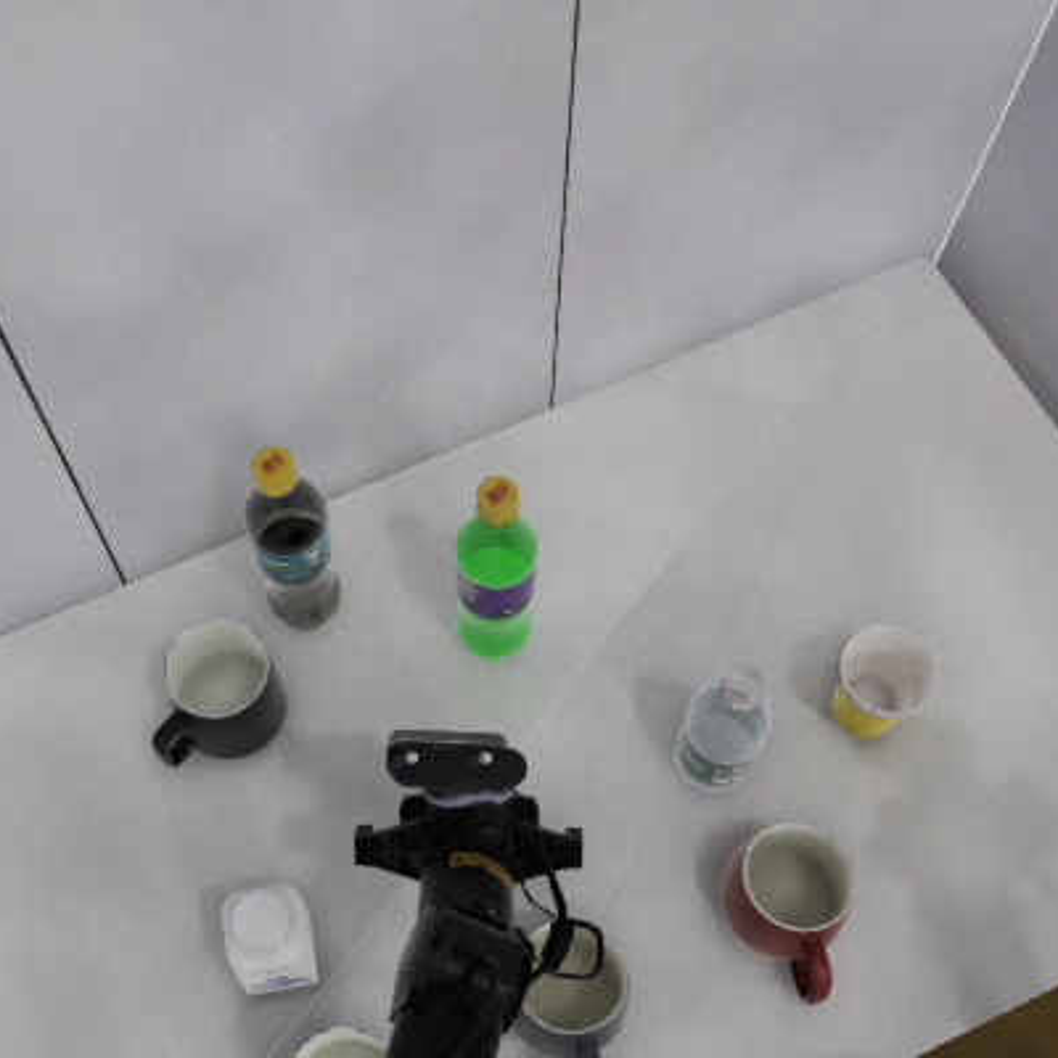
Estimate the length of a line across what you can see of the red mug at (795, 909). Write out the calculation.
Physical span ≈ 9.8 cm
Edges: (754, 951), (848, 857)
Span in pixels = √((848 − 754)² + (951 − 857)²) = 133 px
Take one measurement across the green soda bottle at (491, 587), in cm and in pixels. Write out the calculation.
Physical span ≈ 5.9 cm
Edges: (455, 587), (534, 587)
Span in pixels = 534 − 455 = 79 px
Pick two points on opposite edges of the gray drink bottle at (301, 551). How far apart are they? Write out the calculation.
Physical span ≈ 6.0 cm
Edges: (257, 565), (332, 543)
Span in pixels = √((332 − 257)² + (565 − 543)²) = 78 px
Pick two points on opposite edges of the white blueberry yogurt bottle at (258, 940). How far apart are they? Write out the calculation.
Physical span ≈ 6.1 cm
Edges: (225, 946), (311, 932)
Span in pixels = √((311 − 225)² + (946 − 932)²) = 87 px
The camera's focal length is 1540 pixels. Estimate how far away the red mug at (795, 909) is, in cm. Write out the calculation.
Depth = focal length × physical span / span in pixels = 1540 × 9.8 / 133 = 113.5 cm
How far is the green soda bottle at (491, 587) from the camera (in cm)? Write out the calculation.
Depth = focal length × physical span / span in pixels = 1540 × 5.9 / 79 = 115.0 cm
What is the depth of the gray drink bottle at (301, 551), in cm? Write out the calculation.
Depth = focal length × physical span / span in pixels = 1540 × 6.0 / 78 = 118.5 cm
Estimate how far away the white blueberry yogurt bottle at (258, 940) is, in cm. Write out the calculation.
Depth = focal length × physical span / span in pixels = 1540 × 6.1 / 87 = 108.0 cm
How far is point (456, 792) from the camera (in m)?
0.916
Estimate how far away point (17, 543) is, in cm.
118.6
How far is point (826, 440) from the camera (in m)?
1.342
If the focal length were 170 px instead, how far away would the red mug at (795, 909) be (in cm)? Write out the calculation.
Depth = focal length × physical span / span in pixels = 170 × 9.8 / 133 = 12.5 cm
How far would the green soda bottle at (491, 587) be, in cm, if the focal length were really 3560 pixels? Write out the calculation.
Depth = focal length × physical span / span in pixels = 3560 × 5.9 / 79 = 265.9 cm
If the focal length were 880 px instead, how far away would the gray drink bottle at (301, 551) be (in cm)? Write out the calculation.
Depth = focal length × physical span / span in pixels = 880 × 6.0 / 78 = 67.7 cm
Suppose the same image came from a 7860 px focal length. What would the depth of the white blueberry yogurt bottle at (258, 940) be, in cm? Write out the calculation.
Depth = focal length × physical span / span in pixels = 7860 × 6.1 / 87 = 551.1 cm
